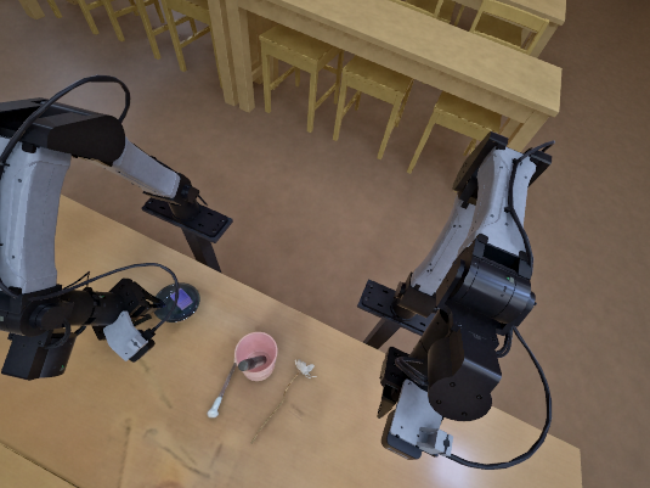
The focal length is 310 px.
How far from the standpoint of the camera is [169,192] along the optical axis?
2.188ft

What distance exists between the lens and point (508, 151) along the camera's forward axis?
41.6 cm

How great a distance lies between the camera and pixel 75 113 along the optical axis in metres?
0.43

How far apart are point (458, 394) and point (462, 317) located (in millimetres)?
81

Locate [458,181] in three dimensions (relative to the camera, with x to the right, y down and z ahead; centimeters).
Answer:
(22.1, -10.1, 50.3)

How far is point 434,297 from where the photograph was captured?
0.59 metres

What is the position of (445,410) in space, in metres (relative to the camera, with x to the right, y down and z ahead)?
(0.117, 0.161, 0.284)

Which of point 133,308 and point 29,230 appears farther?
point 133,308

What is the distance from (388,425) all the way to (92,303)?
19.30 inches

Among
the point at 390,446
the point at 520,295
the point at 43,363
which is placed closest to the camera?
the point at 520,295

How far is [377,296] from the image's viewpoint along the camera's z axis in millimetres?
746

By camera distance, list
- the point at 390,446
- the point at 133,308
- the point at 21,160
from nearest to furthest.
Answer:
the point at 390,446, the point at 21,160, the point at 133,308

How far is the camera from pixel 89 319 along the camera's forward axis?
1.733ft

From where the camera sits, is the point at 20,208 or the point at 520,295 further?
the point at 20,208

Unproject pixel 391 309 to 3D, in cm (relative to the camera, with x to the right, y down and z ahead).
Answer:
(16.1, 15.7, 72.2)

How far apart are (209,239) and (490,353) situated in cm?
69.0

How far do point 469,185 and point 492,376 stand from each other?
1.067 ft

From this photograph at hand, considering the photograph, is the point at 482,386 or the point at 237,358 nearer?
the point at 482,386

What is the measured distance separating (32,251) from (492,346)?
1.793ft

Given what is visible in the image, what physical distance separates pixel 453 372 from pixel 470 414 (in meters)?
0.05

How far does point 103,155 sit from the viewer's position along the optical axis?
45.7 centimetres

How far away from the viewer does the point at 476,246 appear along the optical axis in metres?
0.32

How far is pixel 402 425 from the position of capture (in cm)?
32.9
